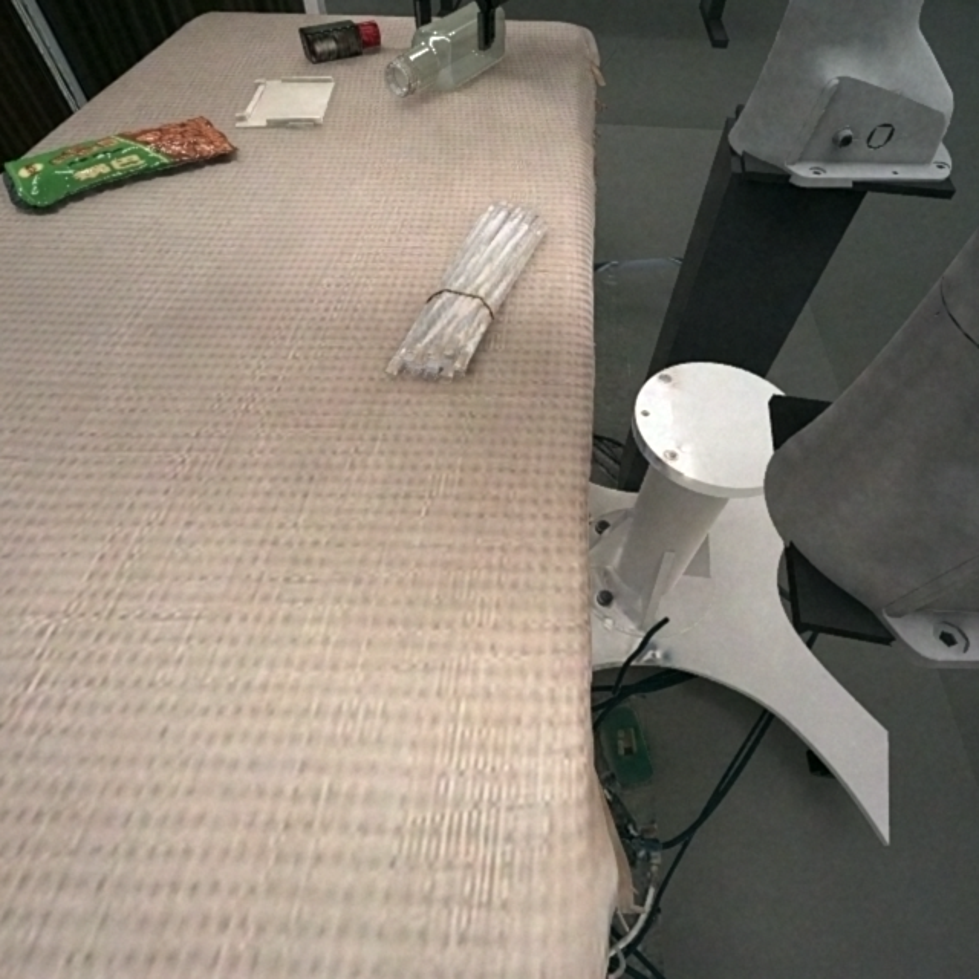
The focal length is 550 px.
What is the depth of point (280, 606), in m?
0.300
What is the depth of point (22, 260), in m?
0.488
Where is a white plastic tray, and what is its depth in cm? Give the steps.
Location: (294, 109)
Edges: (250, 102), (328, 102)
Apparent size = 328 - 250 = 78 px
Physical size ≈ 9.4 cm
Depth = focal length · physical size / apparent size = 550 · 9.4 / 78 = 66.3 cm
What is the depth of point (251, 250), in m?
0.498
